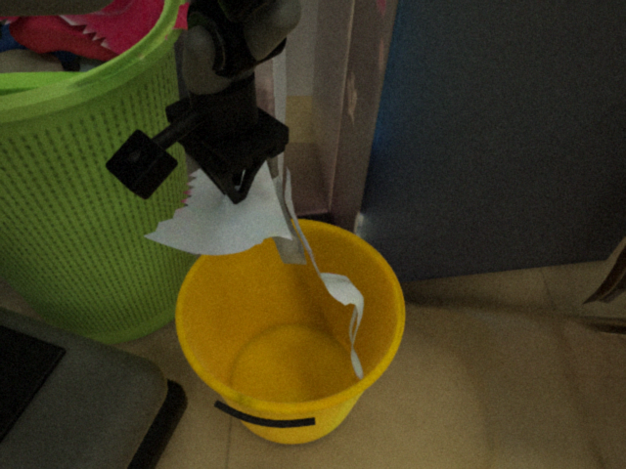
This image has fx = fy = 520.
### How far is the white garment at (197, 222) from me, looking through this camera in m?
Approx. 0.542 m.

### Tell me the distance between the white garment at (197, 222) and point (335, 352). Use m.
Approx. 0.482 m.

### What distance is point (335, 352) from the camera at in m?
Approx. 0.938 m.

